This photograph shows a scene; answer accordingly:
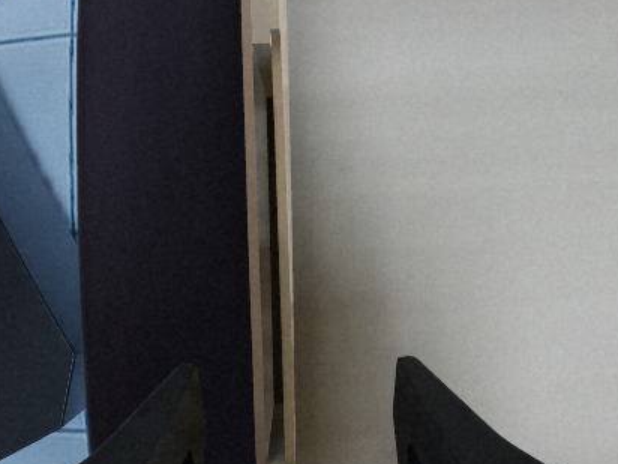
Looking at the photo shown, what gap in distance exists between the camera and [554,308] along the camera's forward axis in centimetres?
16.1

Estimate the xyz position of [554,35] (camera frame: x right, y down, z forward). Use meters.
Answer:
(0.067, -0.051, 0.161)

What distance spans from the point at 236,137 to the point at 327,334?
5.4cm

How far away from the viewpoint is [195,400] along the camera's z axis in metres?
0.10

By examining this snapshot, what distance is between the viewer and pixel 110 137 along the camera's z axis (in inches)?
6.38

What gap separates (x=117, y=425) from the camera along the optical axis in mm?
162

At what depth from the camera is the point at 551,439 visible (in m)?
0.16

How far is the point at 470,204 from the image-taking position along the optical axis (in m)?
0.16

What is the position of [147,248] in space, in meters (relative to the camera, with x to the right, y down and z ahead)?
(-0.041, 0.005, 0.162)

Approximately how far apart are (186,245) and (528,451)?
105 mm

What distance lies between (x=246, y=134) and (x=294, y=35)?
8.0 cm

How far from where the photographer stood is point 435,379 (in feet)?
0.31

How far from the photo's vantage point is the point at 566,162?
0.529ft

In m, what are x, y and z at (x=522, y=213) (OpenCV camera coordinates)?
(0.055, -0.004, 0.161)

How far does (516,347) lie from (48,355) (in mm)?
613

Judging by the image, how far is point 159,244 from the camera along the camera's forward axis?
0.16 m

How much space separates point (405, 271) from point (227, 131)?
0.06 metres

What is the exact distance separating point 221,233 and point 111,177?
32mm
